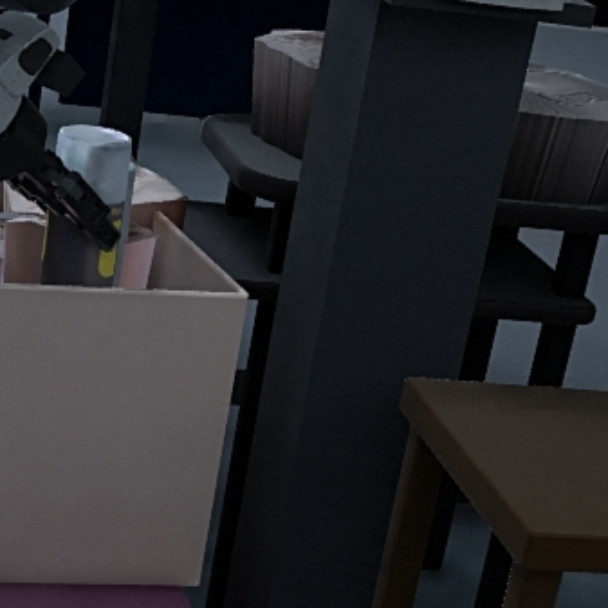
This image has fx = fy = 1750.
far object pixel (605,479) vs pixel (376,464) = pixel (376,464)
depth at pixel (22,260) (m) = 1.64
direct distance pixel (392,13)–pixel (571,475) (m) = 0.41
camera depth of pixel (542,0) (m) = 1.42
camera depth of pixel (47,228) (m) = 1.53
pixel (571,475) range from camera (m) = 1.37
